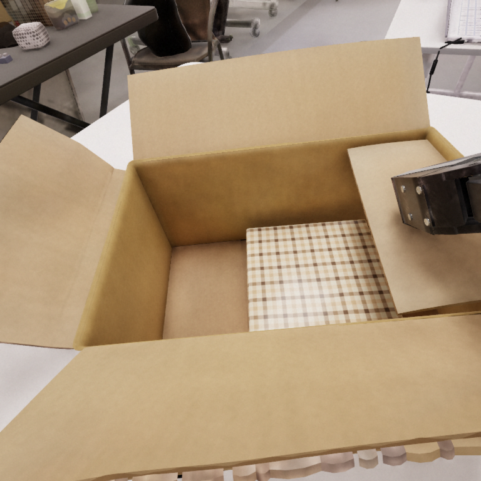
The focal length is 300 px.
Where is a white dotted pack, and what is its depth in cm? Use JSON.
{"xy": [35, 36], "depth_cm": 93.7}
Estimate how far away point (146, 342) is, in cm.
13.3
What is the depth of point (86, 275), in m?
0.159
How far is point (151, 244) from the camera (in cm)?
24.2
